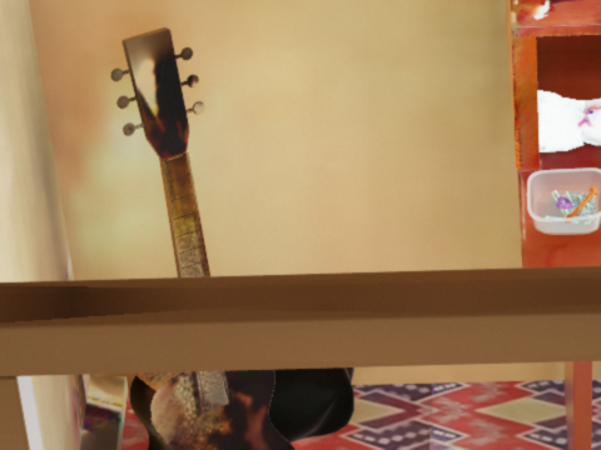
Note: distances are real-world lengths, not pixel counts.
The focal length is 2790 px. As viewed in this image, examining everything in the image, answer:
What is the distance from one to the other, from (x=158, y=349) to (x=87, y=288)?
7.6cm

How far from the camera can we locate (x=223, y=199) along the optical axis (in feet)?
15.440

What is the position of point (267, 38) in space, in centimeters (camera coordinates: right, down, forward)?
(-5.3, -30.0, 447.6)

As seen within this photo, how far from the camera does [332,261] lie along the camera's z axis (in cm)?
479.4

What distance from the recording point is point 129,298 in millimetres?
2180

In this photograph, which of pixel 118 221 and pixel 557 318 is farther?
pixel 118 221

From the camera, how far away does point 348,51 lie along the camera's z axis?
449.0 centimetres

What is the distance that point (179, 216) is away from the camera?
4.453 meters

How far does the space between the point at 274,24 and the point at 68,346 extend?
232.4cm

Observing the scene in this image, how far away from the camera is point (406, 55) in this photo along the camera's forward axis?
14.736ft

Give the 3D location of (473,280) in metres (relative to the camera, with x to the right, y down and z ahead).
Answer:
(0.135, 0.043, 2.171)

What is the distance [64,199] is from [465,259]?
692 mm

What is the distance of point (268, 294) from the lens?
85.57 inches

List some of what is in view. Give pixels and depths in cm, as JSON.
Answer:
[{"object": "clear plastic container", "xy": [539, 188], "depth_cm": 409.0}]

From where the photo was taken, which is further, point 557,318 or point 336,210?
point 336,210

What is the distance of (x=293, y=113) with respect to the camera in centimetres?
457.7

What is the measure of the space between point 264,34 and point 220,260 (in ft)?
1.638

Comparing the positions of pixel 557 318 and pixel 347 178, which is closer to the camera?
pixel 557 318
